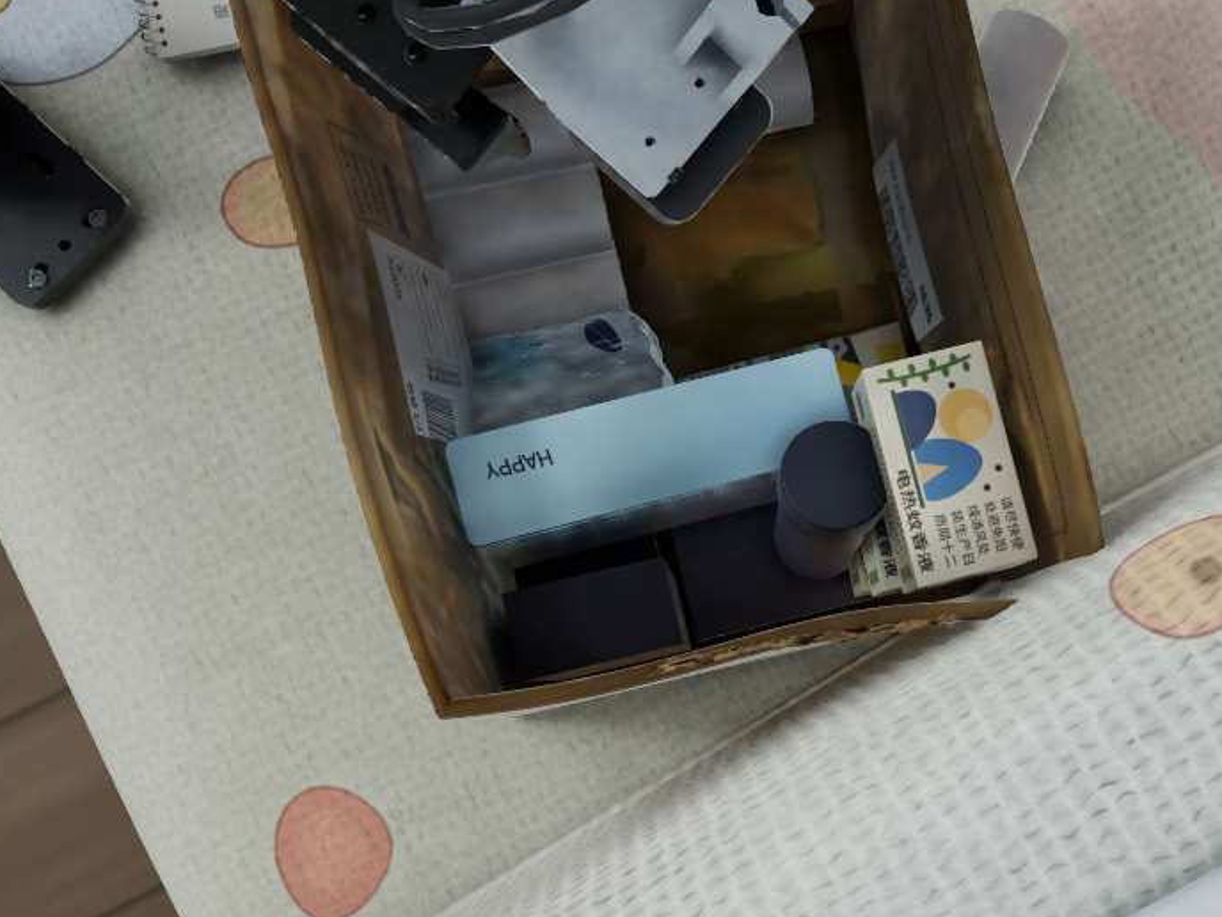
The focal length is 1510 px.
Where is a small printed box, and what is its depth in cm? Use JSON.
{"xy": [940, 516], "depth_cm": 55.7}
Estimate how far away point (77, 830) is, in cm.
110.4
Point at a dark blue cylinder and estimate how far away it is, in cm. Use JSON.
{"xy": [821, 466], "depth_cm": 57.5}
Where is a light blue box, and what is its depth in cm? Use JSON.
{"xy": [670, 432], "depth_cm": 58.1}
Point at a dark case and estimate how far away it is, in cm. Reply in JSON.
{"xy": [606, 603], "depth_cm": 57.0}
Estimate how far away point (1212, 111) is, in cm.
72.0
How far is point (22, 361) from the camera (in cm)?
71.1
